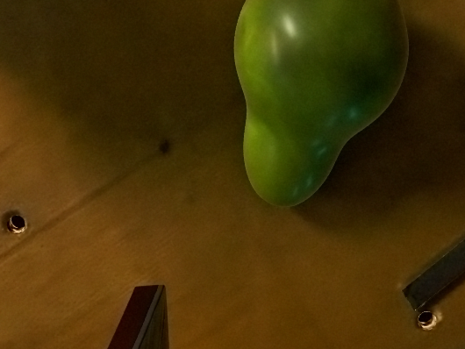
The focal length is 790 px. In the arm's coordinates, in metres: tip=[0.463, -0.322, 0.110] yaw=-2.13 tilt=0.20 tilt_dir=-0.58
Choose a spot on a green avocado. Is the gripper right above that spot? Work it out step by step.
Green avocado: at (316, 37)
Spot straight below the gripper: (320, 212)
Offset right in the picture ≈ -0.004 m
Offset up in the picture ≈ 0.069 m
Picture right, in the arm's axes = (cos(yaw), sin(yaw)) = (cos(-2.13), sin(-2.13)) = (-0.531, -0.848)
Picture up, in the arm's axes = (-sin(yaw), cos(yaw)) = (0.848, -0.531)
Move = offset right · picture right + offset up · picture up = -0.004 · (-0.531, -0.848) + 0.069 · (0.848, -0.531) = (0.061, -0.033) m
Target = tip + move = (0.463, -0.322) + (0.061, -0.033) = (0.524, -0.355) m
Distance to move = √(0.061² + (-0.033)²) = 0.069 m
Lined up (within 0.02 m)? 0.069 ≥ 0.02, so no
